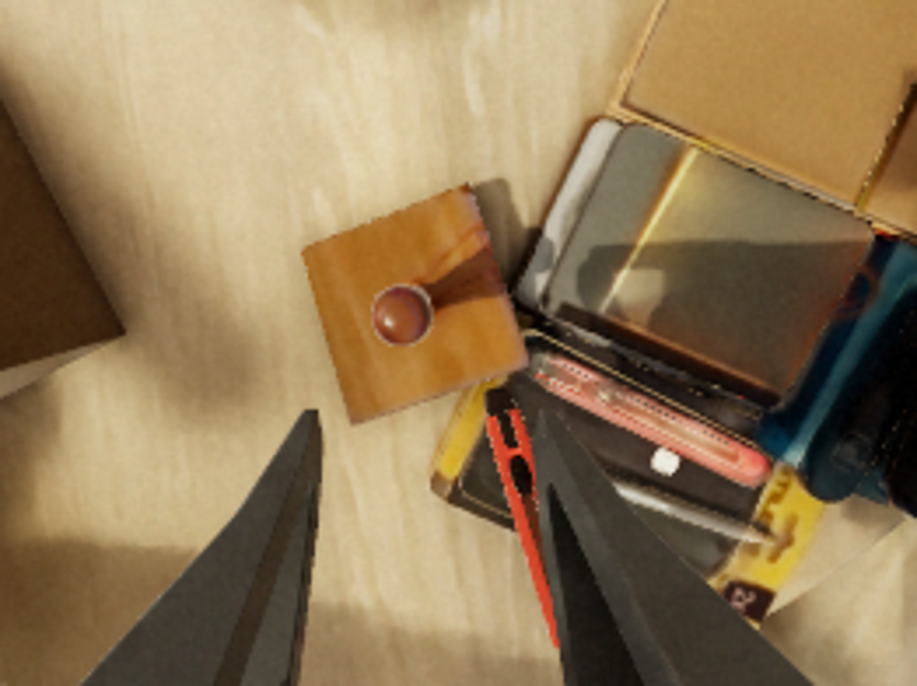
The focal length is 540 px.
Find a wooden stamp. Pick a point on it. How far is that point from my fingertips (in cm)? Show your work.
Where the fingertips would meet: at (428, 426), depth ≈ 12.3 cm
Wooden stamp: at (425, 344), depth ≈ 23.6 cm
Forward = object depth - fingertip depth = 23.6 - 12.3 = 11.3 cm
Right of the fingertips ≈ 0.3 cm
Down from the fingertips ≈ -1.0 cm
Distance = √(forward² + right² + down²) = √(11.3² + 0.3² + (-1.0)²) = 11.3 cm
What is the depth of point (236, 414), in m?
0.26
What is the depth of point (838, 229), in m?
0.23
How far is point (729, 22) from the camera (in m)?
0.22
